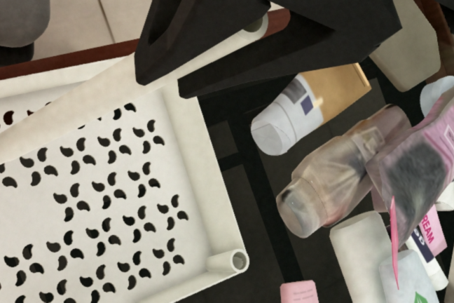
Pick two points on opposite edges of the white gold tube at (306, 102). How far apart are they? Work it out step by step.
Physical size ~ 5.2 cm
Edges: (291, 81), (322, 124)
Size in the image = sqrt((322 - 291)**2 + (124 - 81)**2) = 53 px
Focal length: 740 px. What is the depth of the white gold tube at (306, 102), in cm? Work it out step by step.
Distance from the camera = focal length * physical size / size in the image = 740 * 5.2 / 53 = 72.6 cm
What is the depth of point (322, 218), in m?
0.67
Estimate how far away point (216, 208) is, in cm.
60.1
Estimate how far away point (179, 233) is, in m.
0.60
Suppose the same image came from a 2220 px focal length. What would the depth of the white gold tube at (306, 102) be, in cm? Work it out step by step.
Distance from the camera = focal length * physical size / size in the image = 2220 * 5.2 / 53 = 217.8 cm
